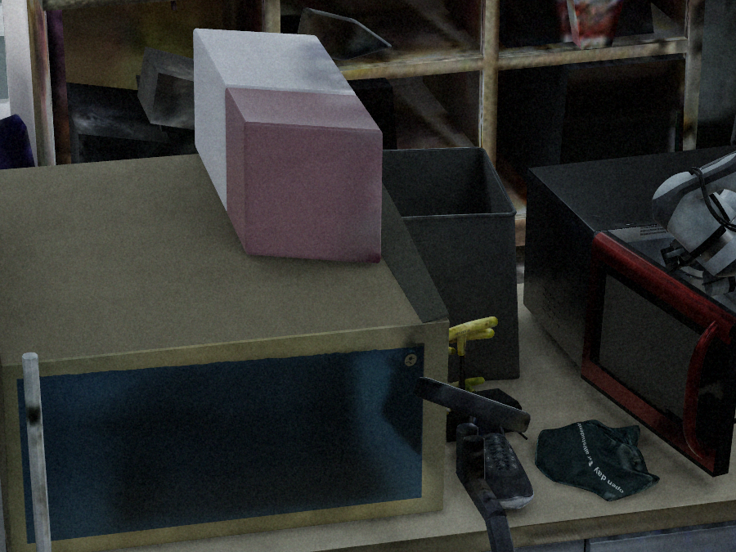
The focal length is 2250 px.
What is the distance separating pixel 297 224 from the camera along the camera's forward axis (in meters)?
3.497

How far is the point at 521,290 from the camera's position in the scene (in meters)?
4.171

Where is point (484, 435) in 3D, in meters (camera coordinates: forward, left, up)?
(3.512, -0.182, -0.249)

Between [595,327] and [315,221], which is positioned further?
[595,327]

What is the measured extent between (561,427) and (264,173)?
669 millimetres

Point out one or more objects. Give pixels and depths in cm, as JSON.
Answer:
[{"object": "teal cloth", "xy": [601, 465], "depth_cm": 352.0}]

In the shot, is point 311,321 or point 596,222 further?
point 596,222

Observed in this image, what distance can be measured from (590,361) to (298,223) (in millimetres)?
596

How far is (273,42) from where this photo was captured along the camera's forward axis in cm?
377.6

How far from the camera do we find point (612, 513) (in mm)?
3458

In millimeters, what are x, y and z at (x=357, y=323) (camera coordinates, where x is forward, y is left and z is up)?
(3320, 15, -70)

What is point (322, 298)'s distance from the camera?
3397mm

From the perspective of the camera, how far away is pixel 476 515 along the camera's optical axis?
3.447 metres

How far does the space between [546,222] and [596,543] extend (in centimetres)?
67.8

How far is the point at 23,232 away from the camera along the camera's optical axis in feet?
11.819

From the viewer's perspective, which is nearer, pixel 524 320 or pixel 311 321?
pixel 311 321

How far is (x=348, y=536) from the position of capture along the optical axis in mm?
3388

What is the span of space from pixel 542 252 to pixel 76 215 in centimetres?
83.7
